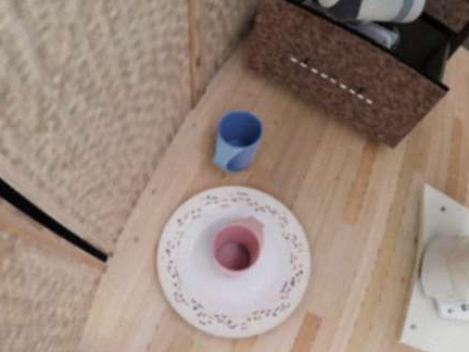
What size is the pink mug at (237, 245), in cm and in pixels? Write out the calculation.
Physical size ~ 9.6 cm
Edge pixels: (237, 219), (237, 278)
Apparent size = 278 - 219 = 59 px
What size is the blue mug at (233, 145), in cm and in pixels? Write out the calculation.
Physical size ~ 11.5 cm
Edge pixels: (224, 170), (247, 111)
Apparent size = sqrt((247 - 224)**2 + (170 - 111)**2) = 63 px
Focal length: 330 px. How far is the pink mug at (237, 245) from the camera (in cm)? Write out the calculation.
Depth = focal length * physical size / apparent size = 330 * 9.6 / 59 = 53.7 cm
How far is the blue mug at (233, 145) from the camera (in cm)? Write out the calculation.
Depth = focal length * physical size / apparent size = 330 * 11.5 / 63 = 60.2 cm
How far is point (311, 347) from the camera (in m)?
0.553
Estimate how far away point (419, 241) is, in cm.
66.1
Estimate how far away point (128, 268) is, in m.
0.536
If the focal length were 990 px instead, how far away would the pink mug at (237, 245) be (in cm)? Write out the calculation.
Depth = focal length * physical size / apparent size = 990 * 9.6 / 59 = 161.1 cm
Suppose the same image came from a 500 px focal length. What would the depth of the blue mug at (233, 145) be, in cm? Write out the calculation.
Depth = focal length * physical size / apparent size = 500 * 11.5 / 63 = 91.3 cm
